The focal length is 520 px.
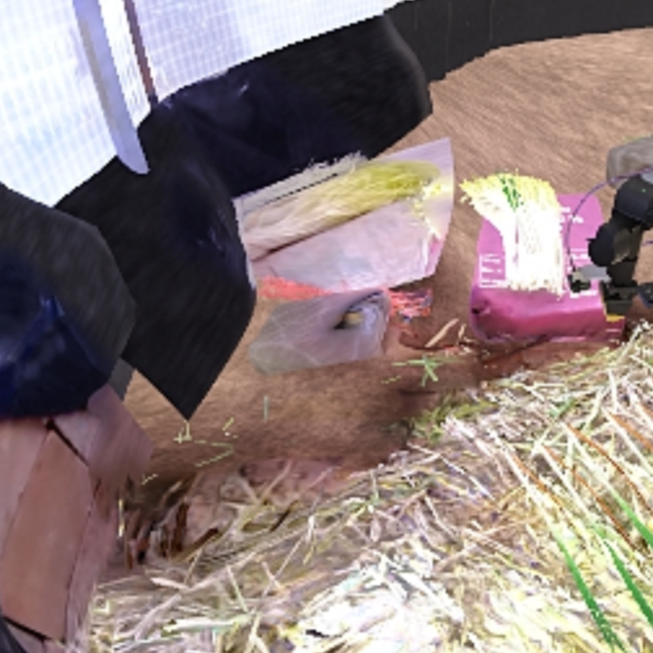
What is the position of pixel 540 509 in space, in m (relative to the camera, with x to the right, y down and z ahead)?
(0.336, 0.322, 0.786)

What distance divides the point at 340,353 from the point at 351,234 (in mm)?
591

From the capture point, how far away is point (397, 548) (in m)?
0.80

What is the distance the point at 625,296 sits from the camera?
829 millimetres

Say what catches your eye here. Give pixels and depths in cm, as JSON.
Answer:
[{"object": "translucent plastic bag", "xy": [322, 338], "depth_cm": 132.6}, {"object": "plastic sheet", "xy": [413, 218], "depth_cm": 179.0}, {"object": "yellow-green white stalks", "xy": [516, 260], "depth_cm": 120.5}]

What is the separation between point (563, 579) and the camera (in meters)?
0.70

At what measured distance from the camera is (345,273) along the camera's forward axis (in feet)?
5.39

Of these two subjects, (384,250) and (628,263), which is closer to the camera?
(628,263)

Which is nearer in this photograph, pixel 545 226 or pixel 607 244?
pixel 607 244

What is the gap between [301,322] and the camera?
137.8 centimetres

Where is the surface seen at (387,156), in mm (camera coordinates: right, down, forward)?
(262, -751, 2194)

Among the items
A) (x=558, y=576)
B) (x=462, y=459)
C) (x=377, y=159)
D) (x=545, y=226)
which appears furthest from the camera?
(x=377, y=159)

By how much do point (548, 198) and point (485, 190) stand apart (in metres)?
0.19

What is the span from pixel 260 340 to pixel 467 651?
91.1 cm

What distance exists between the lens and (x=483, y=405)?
3.849ft

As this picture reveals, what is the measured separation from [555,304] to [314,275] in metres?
0.79

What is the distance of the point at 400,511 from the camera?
2.810 feet

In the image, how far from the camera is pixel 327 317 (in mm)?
1370
